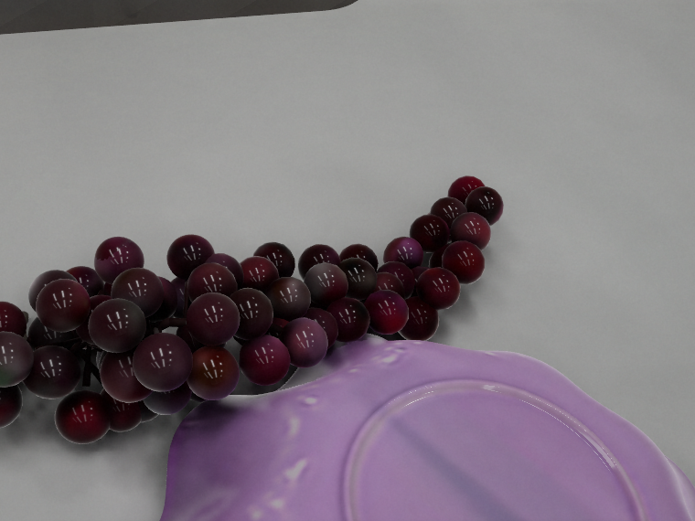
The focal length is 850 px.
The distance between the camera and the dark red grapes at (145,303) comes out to 289 mm.
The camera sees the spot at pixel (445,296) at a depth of 361 mm.
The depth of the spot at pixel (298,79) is 518 mm.
